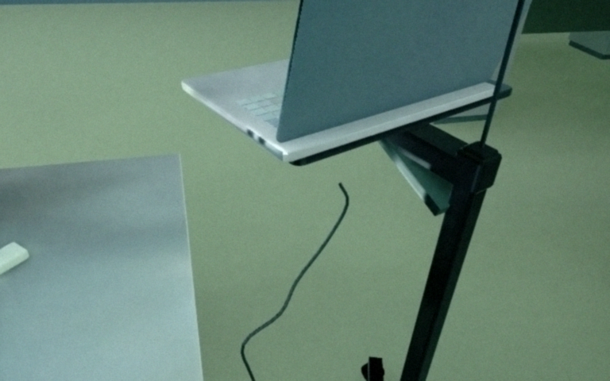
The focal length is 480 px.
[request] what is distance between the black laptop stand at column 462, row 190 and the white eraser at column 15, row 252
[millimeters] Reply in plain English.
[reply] Around 544 millimeters.
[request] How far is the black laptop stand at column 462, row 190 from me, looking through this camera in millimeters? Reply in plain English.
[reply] The black laptop stand at column 462, row 190 sits about 547 millimeters away.
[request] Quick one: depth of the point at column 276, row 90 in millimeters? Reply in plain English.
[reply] Somewhere near 612 millimeters.
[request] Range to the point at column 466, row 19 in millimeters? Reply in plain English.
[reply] Somewhere near 523 millimeters.
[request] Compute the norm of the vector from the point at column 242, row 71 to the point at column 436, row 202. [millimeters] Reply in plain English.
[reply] 322 millimeters or so.
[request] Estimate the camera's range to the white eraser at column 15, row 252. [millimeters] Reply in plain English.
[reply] Roughly 585 millimeters.
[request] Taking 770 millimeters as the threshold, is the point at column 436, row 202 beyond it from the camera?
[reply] no
